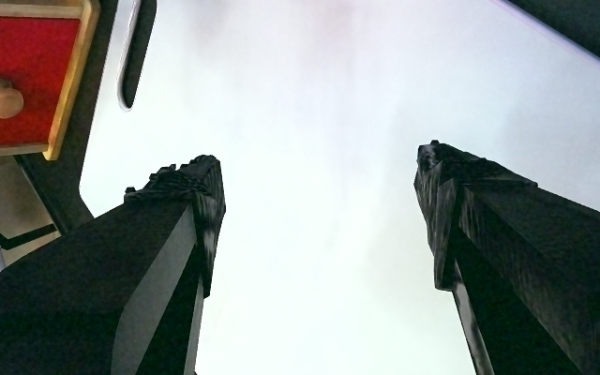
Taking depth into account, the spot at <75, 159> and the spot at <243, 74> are 23.1 cm apart.
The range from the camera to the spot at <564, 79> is 21.2 cm.
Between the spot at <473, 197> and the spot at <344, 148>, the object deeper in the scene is the spot at <344, 148>.
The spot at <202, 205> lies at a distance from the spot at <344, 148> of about 17.4 cm.
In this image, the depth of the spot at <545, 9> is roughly 21.9 cm.
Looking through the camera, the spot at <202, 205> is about 11.9 cm away.
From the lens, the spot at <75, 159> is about 51.3 cm away.
